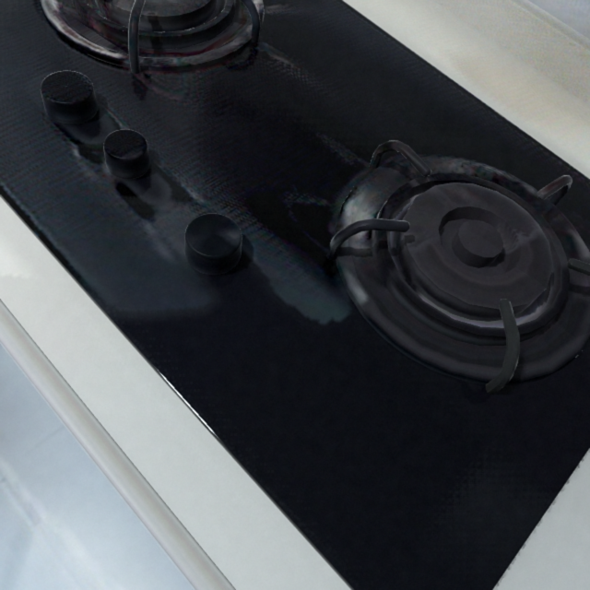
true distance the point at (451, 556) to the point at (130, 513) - 865 mm
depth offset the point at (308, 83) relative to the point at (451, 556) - 199 mm
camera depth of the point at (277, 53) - 539 mm
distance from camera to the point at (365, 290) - 406 mm
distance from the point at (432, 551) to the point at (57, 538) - 901 mm
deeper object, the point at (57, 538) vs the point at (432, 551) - the point at (57, 538)
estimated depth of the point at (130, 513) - 1045 mm
